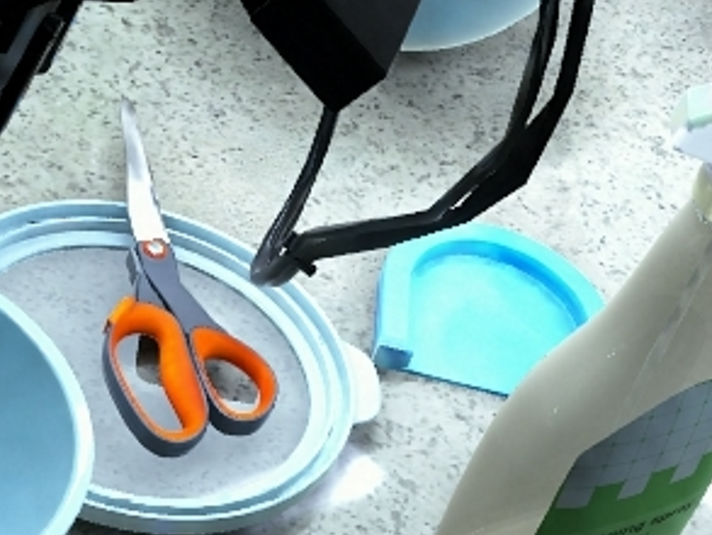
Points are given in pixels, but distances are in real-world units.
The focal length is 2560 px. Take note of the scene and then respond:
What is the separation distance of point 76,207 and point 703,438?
0.31 m

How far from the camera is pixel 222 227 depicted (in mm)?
1184

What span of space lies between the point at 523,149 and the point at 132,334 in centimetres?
46.2

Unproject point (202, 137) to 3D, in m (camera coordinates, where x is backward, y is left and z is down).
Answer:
(-1.227, 0.073, -0.062)

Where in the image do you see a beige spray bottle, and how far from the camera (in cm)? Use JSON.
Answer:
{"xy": [591, 507], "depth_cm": 100.6}

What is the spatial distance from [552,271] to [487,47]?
183 millimetres

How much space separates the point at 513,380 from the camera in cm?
116.3

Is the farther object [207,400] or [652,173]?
[652,173]

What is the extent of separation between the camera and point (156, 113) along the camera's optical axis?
4.033ft

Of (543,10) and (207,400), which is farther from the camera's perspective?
(207,400)

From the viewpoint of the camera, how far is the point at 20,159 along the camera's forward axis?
46.31 inches

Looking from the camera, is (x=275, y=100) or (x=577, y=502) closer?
(x=577, y=502)

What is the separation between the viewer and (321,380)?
1.12m

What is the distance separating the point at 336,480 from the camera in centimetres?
108.9

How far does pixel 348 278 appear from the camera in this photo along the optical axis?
3.888 feet

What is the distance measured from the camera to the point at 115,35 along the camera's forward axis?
126.3 centimetres

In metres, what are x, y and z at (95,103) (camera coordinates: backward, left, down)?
(-1.221, 0.123, -0.078)

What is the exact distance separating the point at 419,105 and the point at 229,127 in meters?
0.11
